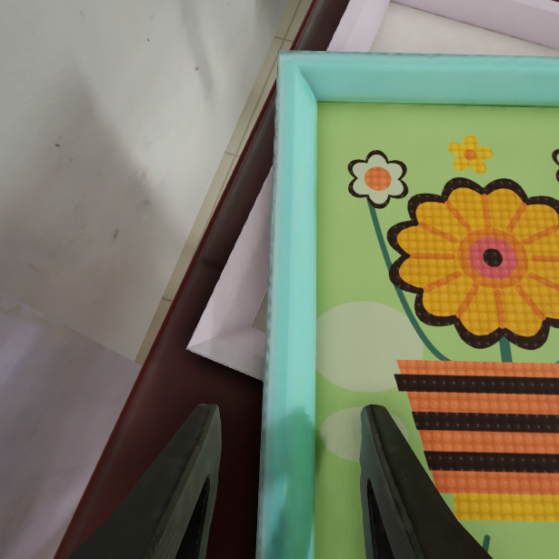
Distance of the spot at pixel (457, 494) from camera < 0.04 m? (yes/no)
no
Give me the depth of the spot at pixel (439, 116). Measure in m. Answer in a sentence.
The picture puts the spot at pixel (439, 116) at a depth of 0.139 m.
How far is the spot at pixel (6, 348) from me, looking through this camera, in m? Answer in a sentence.
In this image, the depth of the spot at pixel (6, 348) is roughly 0.444 m.
